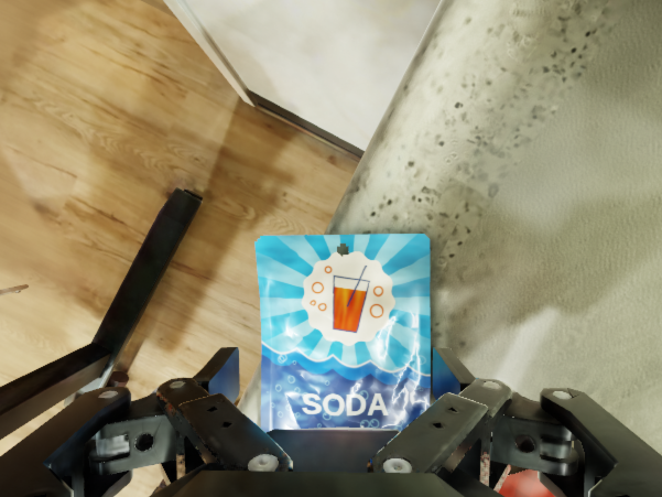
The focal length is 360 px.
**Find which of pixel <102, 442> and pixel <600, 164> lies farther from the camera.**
pixel <600, 164>

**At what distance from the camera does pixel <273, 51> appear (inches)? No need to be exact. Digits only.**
23

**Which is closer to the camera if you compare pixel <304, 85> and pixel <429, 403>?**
pixel <429, 403>

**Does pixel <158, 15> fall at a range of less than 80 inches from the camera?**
yes

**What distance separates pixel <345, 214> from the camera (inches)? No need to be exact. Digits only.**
7

